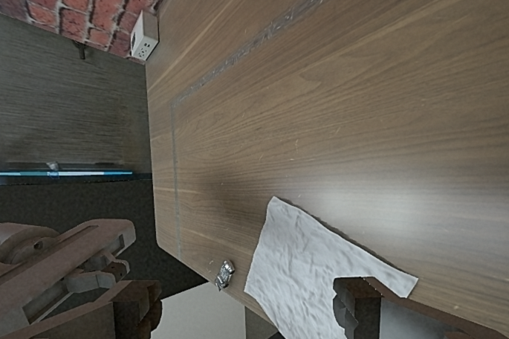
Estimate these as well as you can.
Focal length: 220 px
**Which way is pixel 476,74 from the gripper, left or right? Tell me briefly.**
Pretty sure it's right.

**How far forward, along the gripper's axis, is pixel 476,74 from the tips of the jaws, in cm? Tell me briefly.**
About 9.2 centimetres.

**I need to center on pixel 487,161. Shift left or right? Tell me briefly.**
Right, I think.

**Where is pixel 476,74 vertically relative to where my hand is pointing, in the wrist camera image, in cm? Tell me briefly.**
Moving 12.6 centimetres up aligns it.

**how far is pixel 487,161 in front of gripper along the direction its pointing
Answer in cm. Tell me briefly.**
Pixel 487,161 is 8.5 centimetres ahead.

